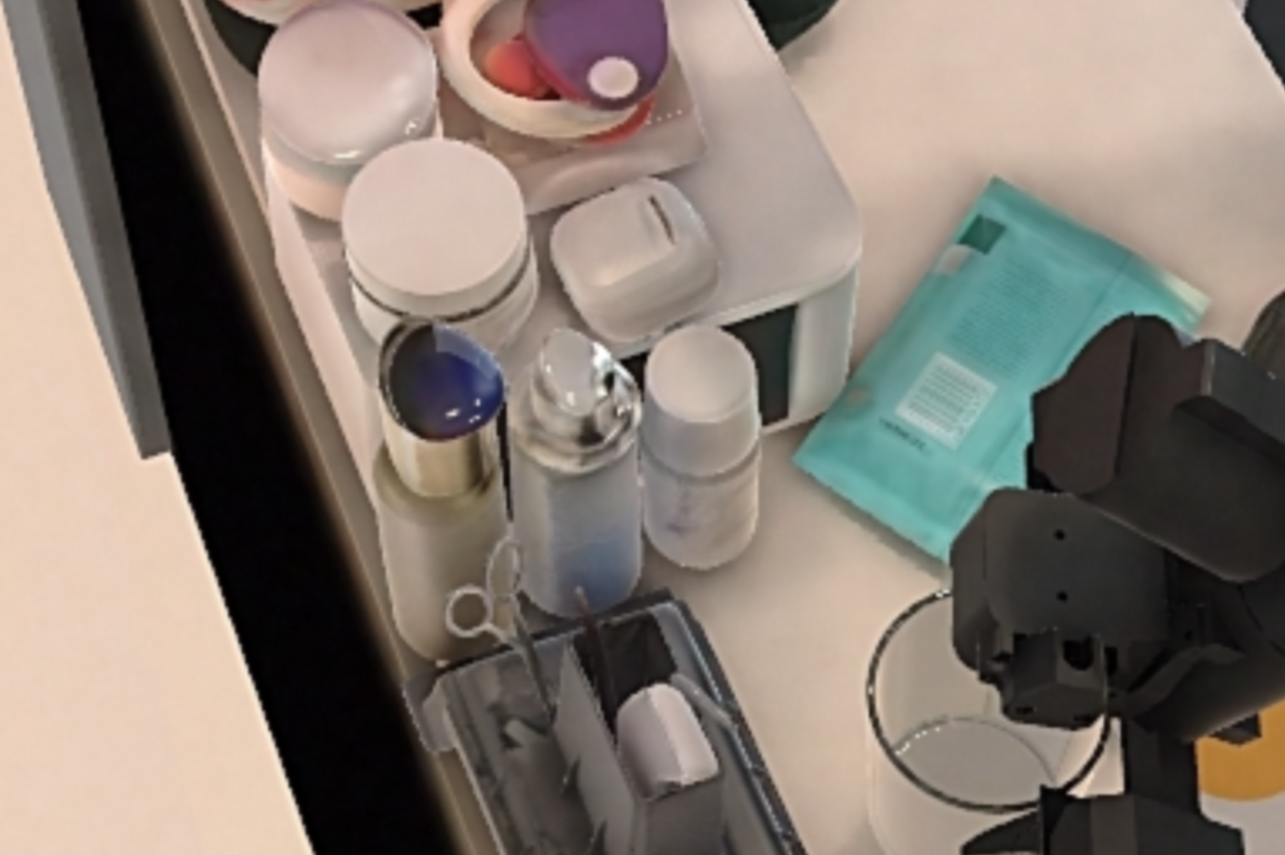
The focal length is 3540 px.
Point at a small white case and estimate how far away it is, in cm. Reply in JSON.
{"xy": [649, 279], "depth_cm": 124.1}
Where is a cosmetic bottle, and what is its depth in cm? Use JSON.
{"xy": [555, 497], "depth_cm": 121.5}
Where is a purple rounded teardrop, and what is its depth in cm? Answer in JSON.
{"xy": [608, 65], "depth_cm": 125.4}
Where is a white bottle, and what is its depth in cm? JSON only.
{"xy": [702, 504], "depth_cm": 125.5}
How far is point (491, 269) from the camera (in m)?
1.206
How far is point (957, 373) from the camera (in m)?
1.328
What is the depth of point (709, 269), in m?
1.251
